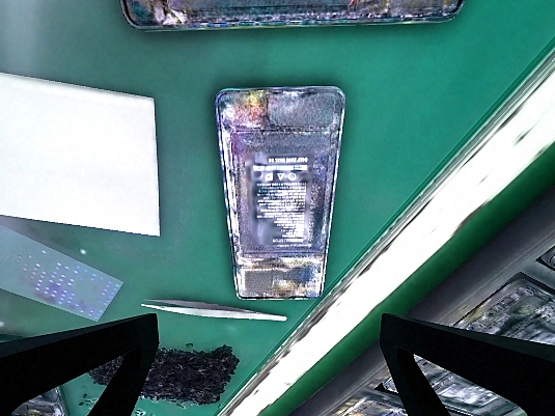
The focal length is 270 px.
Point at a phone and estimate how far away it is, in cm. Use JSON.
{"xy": [297, 132], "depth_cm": 16.3}
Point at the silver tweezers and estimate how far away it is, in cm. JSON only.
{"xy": [230, 312], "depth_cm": 24.7}
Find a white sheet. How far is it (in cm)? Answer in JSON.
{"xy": [31, 139], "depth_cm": 17.1}
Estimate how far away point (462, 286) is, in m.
0.232
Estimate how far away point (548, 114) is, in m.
0.163
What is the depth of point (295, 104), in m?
0.155
